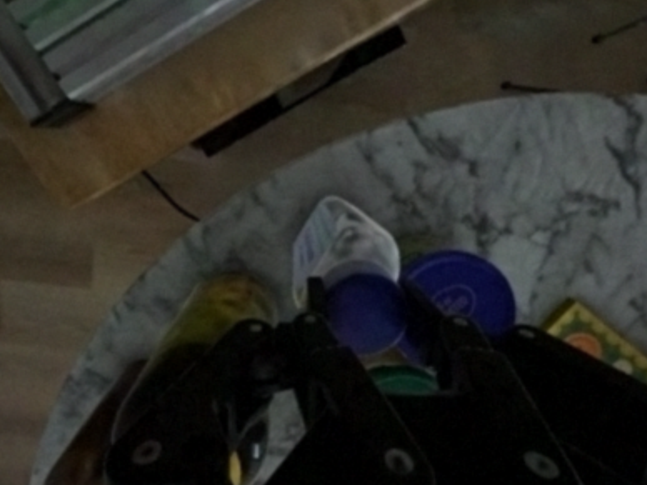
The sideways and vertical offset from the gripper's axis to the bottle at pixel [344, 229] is 0.4 centimetres left and 2.8 centimetres up.
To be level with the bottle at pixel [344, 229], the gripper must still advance 1.8 centimetres.
